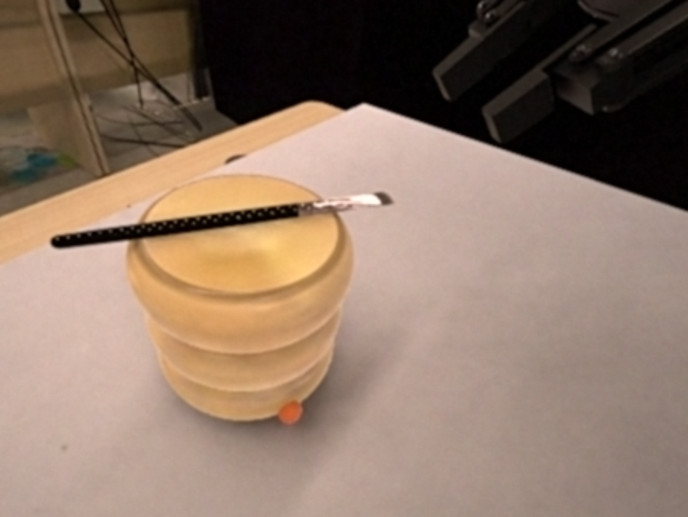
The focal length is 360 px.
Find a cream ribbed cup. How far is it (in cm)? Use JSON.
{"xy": [244, 330], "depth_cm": 13.1}
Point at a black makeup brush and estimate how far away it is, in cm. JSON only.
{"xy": [250, 218], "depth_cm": 15.5}
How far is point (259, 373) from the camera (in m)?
0.16
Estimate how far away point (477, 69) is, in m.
0.15
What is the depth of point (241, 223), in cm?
15.5
